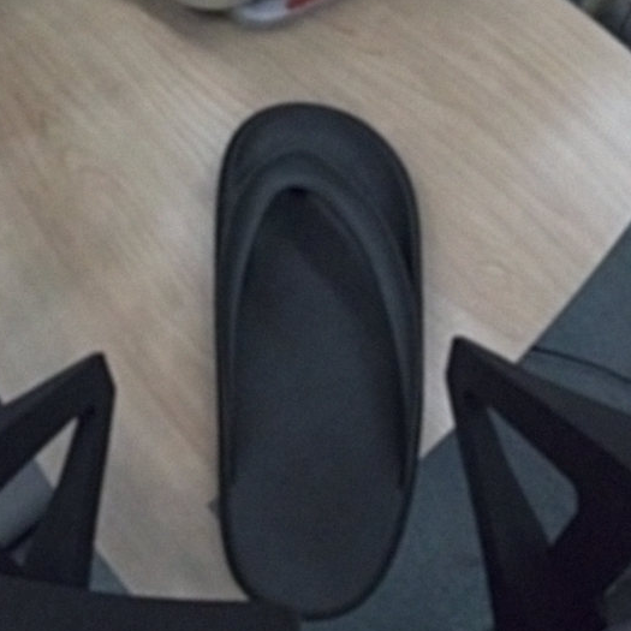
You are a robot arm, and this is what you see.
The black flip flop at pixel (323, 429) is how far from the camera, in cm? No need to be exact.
Depth: 21 centimetres.

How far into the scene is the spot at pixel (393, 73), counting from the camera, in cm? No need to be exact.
Roughly 30 centimetres.

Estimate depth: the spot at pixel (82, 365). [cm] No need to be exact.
I'd estimate 10 centimetres.

